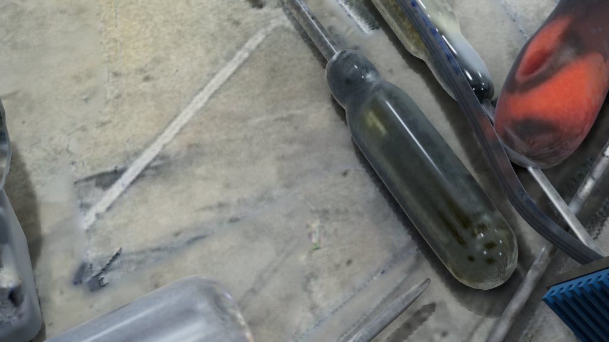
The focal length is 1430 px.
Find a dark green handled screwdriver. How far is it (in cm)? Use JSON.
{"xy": [490, 256], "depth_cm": 38.5}
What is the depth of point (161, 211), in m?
0.430
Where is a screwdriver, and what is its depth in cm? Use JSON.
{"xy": [541, 262], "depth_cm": 39.3}
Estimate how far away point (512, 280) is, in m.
0.403
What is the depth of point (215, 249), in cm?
42.0
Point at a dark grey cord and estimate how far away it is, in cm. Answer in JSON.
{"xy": [508, 184], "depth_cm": 38.8}
